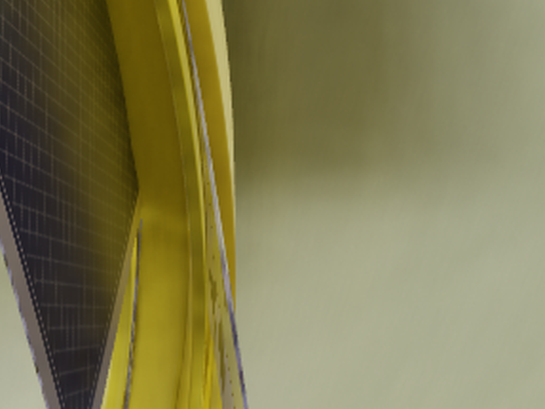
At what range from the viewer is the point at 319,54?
18.5 centimetres

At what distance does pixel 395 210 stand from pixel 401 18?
43 millimetres

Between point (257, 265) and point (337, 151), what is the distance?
32mm

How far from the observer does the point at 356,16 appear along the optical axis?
0.181 m

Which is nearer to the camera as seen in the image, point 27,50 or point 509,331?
point 27,50

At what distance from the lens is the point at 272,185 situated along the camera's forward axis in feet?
0.650

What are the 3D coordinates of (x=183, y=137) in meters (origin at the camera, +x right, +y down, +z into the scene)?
(-0.014, -0.010, 0.143)

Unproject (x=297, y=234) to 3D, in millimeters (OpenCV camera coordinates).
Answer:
(5, 7, 204)

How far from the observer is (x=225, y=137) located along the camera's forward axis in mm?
144

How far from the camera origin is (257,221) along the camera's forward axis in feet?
0.663

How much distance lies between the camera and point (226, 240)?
0.499 feet

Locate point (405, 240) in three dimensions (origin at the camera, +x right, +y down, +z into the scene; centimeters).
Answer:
(2.9, 0.8, 20.7)

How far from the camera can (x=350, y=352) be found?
0.221 metres

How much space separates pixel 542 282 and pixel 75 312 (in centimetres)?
13.0

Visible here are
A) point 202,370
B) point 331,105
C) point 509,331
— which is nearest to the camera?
point 202,370

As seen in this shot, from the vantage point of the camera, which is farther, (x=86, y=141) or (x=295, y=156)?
(x=295, y=156)

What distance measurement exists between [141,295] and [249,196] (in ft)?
0.104

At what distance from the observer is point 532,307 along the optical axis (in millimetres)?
218

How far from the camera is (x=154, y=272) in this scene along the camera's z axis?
0.184 meters

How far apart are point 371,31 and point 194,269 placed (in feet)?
0.203

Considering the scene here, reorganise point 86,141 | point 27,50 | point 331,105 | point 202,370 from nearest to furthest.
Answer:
point 27,50 < point 86,141 < point 202,370 < point 331,105

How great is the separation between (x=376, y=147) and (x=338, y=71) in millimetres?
19

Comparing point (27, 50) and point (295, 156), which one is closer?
point (27, 50)
